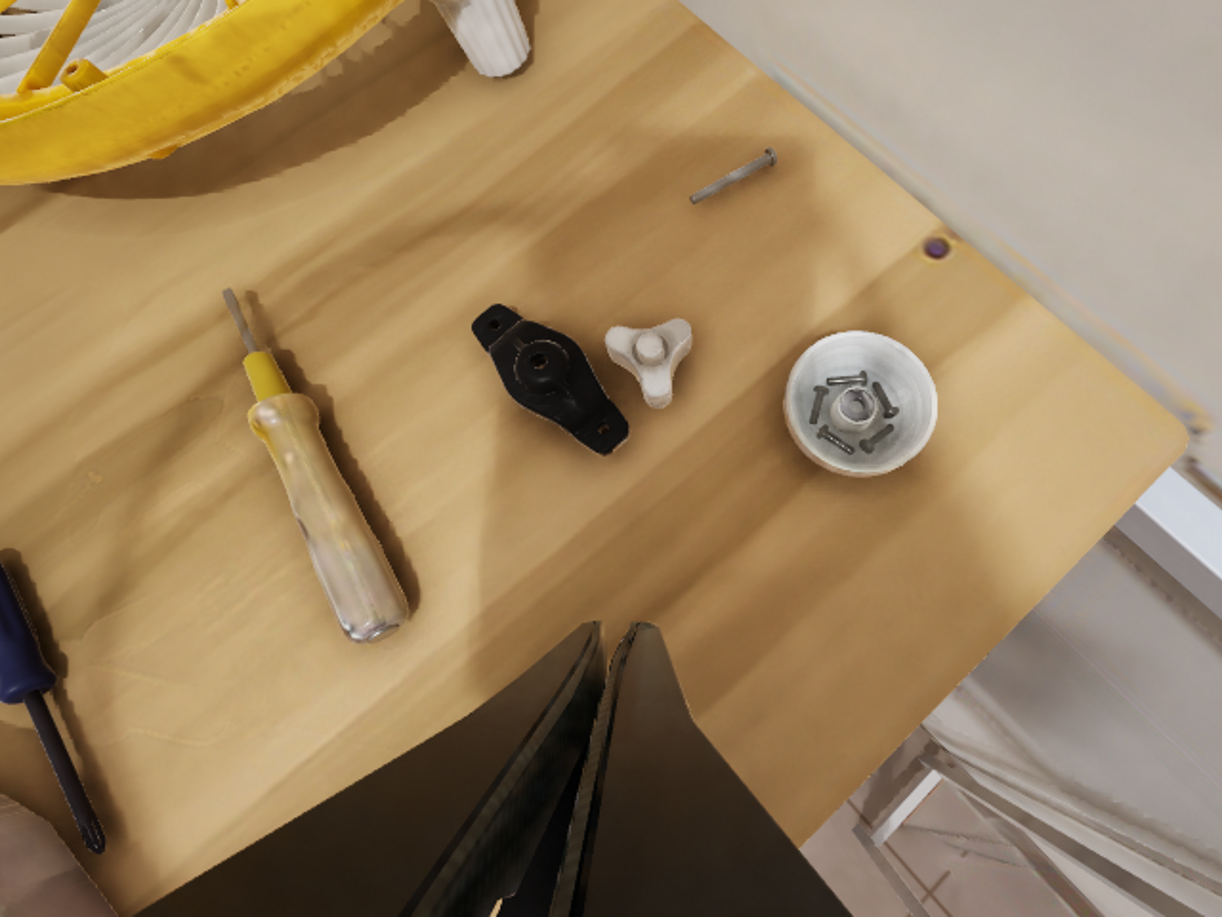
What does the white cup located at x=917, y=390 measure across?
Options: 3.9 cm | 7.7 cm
3.9 cm
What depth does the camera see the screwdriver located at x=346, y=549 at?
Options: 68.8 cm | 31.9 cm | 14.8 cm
14.8 cm
